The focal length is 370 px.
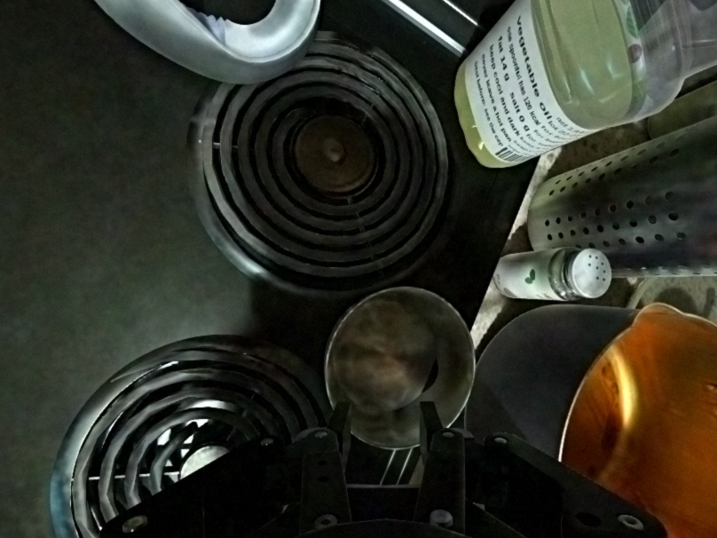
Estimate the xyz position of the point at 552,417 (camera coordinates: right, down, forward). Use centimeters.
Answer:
(13.4, 10.2, 24.5)

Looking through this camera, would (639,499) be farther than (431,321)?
Yes

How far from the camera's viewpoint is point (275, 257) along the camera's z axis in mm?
269

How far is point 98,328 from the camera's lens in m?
0.253

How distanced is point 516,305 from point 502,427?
0.454 ft

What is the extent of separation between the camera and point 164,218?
10.41 inches

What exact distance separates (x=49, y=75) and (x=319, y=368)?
265mm

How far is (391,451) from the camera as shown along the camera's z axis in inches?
11.54

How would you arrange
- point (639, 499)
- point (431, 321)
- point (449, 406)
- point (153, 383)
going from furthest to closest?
point (639, 499) > point (431, 321) > point (449, 406) > point (153, 383)

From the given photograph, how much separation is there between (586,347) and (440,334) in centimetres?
10.7

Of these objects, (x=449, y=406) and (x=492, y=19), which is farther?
(x=492, y=19)

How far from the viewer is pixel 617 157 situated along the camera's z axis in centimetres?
30.0

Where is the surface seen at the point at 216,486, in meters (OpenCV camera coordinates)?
(-0.041, 0.064, 0.113)

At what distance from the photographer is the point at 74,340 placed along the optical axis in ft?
0.821

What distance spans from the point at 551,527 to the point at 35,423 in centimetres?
28.8

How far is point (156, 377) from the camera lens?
0.252 meters

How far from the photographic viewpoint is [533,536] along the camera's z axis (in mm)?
112
